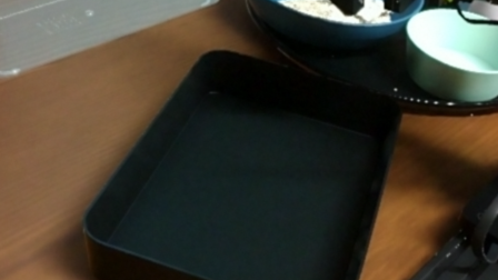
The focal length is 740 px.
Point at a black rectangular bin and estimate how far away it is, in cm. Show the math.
Pixel: (279, 207)
Edges: (130, 151), (372, 232)
Size in the image = √((372 − 130)² + (232 − 151)²) = 255 px
Actual size ≈ 18.9 cm
Depth = focal length × actual size / size in the image = 740 × 18.9 / 255 = 54.8 cm
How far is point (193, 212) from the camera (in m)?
0.570
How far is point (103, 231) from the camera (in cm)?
52.5
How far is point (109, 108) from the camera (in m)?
0.665
